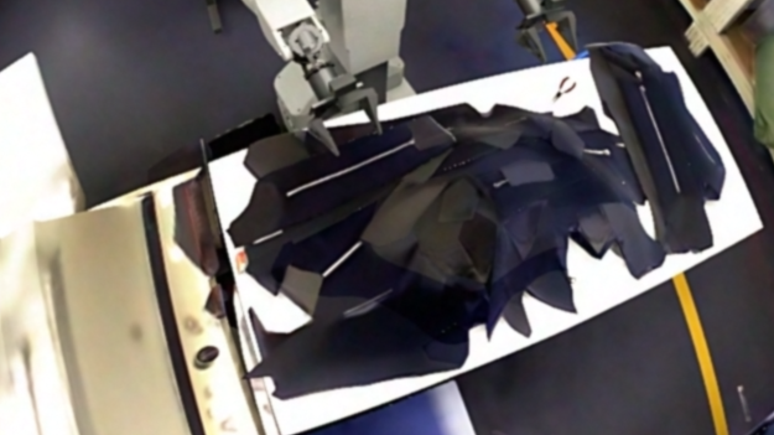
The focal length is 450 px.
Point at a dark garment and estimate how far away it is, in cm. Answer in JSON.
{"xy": [385, 155], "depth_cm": 94.3}
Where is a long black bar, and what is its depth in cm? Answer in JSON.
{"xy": [149, 205], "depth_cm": 101.9}
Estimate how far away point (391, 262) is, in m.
0.866
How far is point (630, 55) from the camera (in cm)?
101.0
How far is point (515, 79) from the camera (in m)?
1.031
